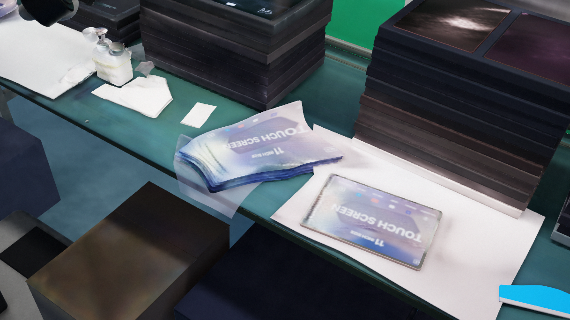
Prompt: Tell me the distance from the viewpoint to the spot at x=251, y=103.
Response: Approx. 1.48 m

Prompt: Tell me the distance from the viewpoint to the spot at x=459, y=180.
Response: Approx. 1.26 m

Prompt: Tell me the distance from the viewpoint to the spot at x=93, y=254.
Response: Approx. 1.47 m

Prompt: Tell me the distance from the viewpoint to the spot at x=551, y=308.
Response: Approx. 1.07 m

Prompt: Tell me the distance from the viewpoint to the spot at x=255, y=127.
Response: Approx. 1.39 m

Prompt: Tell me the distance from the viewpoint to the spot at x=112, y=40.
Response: Approx. 1.67 m

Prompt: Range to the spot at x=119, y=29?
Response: Approx. 1.65 m

